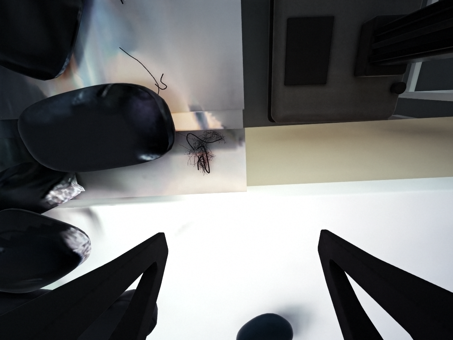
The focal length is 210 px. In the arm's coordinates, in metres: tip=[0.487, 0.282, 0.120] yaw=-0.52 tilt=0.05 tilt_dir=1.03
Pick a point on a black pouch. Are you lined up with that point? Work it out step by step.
Black pouch: pixel (75, 120)
Spot straight below the gripper: (241, 154)
Offset right in the image ≈ -0.158 m
Offset up in the image ≈ 0.049 m
Image right, in the arm's axes = (cos(yaw), sin(yaw)) = (cos(-0.52), sin(-0.52)) = (0.868, -0.497)
Image up, in the arm's axes = (-sin(yaw), cos(yaw)) = (0.497, 0.868)
Move = offset right × image right + offset up × image up = -0.158 × (0.868, -0.497) + 0.049 × (0.497, 0.868) = (-0.113, 0.121) m
Target = tip + move = (0.487, 0.282) + (-0.113, 0.121) = (0.374, 0.403) m
Distance to move = √((-0.113)² + 0.121²) = 0.166 m
Lined up (within 0.02 m)? 0.166 ≥ 0.02, so no
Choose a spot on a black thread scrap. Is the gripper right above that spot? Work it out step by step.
Black thread scrap: pixel (204, 150)
Spot straight below the gripper: (241, 154)
Offset right in the image ≈ -0.042 m
Offset up in the image ≈ 0.009 m
Image right, in the arm's axes = (cos(yaw), sin(yaw)) = (cos(-0.52), sin(-0.52)) = (0.868, -0.497)
Image up, in the arm's axes = (-sin(yaw), cos(yaw)) = (0.497, 0.868)
Move = offset right × image right + offset up × image up = -0.042 × (0.868, -0.497) + 0.009 × (0.497, 0.868) = (-0.032, 0.029) m
Target = tip + move = (0.487, 0.282) + (-0.032, 0.029) = (0.455, 0.311) m
Distance to move = √((-0.032)² + 0.029²) = 0.043 m
Lined up (within 0.02 m)? 0.043 ≥ 0.02, so no
